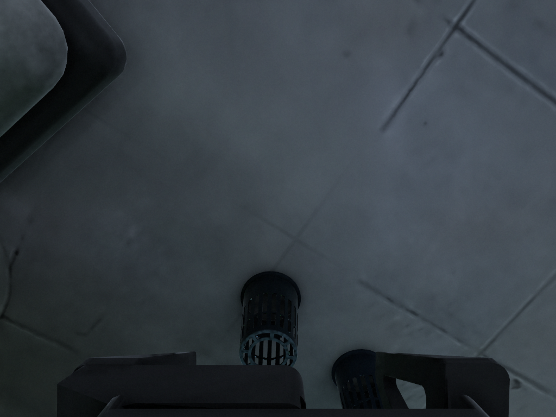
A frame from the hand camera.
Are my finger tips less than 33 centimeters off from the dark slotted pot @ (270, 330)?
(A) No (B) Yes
B
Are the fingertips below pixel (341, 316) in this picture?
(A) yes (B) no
A
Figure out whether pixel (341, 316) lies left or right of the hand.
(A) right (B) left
A
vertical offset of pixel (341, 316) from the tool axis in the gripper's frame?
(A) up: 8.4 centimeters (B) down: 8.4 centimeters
B
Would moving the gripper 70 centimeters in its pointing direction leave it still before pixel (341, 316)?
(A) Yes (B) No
B
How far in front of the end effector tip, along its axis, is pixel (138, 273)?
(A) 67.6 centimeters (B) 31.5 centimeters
B
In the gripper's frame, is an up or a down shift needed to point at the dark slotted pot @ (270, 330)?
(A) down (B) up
A
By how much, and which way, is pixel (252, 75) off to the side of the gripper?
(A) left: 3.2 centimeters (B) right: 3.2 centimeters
A
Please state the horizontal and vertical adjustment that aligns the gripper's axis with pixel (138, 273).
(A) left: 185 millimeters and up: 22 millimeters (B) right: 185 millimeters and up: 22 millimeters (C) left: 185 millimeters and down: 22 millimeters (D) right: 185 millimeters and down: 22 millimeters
C
